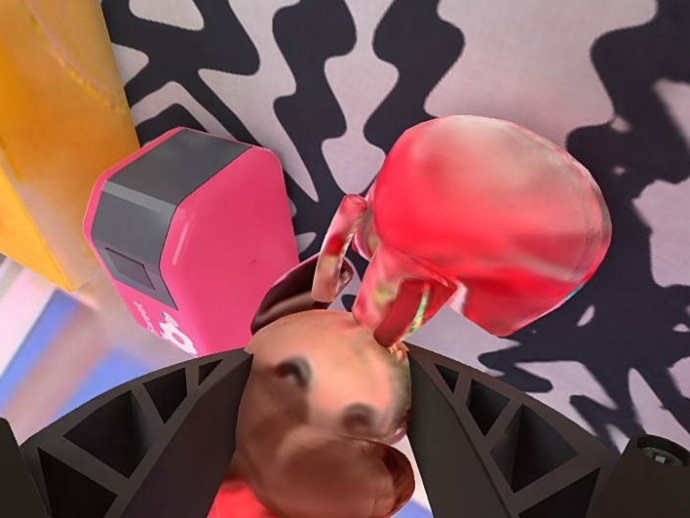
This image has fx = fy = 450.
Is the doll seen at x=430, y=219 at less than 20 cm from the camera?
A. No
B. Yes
B
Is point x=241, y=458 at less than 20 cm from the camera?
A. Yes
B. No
A
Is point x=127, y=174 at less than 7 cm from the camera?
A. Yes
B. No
B
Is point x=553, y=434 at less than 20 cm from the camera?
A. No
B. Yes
B
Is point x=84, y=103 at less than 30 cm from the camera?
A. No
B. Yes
B
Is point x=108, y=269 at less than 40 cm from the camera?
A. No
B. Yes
B
